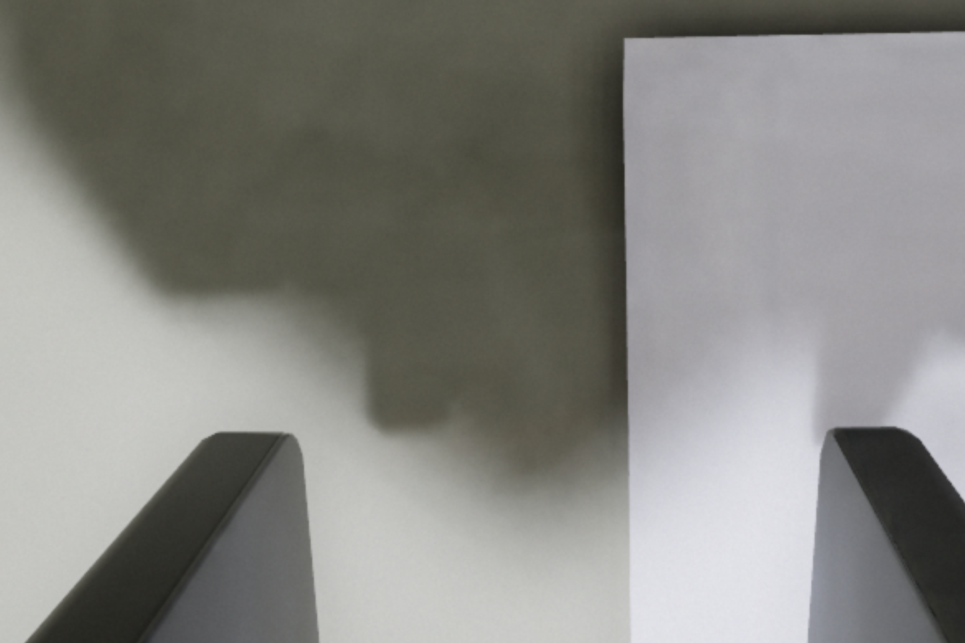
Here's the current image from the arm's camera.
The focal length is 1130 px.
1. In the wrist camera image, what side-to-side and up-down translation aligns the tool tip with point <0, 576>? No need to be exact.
left: 0.06 m, down: 0.02 m
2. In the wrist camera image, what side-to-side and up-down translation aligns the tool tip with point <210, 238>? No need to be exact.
left: 0.03 m, up: 0.02 m
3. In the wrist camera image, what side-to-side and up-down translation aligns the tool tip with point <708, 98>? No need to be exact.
right: 0.01 m, up: 0.03 m
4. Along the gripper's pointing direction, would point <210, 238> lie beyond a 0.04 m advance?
no
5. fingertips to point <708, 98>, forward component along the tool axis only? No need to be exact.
0.02 m
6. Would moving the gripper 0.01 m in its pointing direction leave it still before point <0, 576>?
yes
